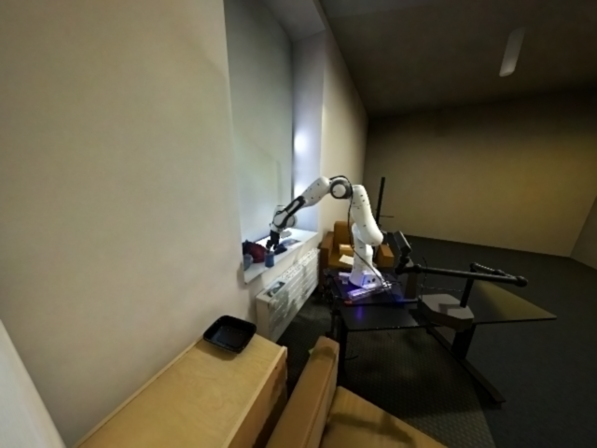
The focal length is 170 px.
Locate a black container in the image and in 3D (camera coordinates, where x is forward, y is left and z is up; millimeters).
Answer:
(227,339), at (813, 335, -541)

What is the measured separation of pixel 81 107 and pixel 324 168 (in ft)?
6.545

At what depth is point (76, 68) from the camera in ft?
1.567

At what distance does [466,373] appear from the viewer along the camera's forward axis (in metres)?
1.363

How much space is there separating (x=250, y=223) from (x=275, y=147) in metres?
0.893

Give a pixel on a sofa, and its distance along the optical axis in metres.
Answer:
(320,385), 0.673 metres

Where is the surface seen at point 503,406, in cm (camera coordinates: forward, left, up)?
(117.0, -138.4, -123.2)

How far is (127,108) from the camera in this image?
0.574 meters

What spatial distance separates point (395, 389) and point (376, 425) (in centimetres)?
71.8

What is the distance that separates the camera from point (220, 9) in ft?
2.628

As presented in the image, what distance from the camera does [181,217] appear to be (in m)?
0.768

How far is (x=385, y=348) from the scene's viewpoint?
61.33 inches

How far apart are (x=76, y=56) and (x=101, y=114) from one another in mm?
136

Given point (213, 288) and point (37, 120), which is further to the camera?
point (213, 288)

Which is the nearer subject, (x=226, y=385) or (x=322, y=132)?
(x=226, y=385)

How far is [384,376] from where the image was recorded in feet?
4.387

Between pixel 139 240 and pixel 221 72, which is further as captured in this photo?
pixel 221 72

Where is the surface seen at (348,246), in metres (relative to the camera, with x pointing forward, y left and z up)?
(2.351, -0.678, -0.310)

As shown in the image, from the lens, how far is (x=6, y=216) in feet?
1.370
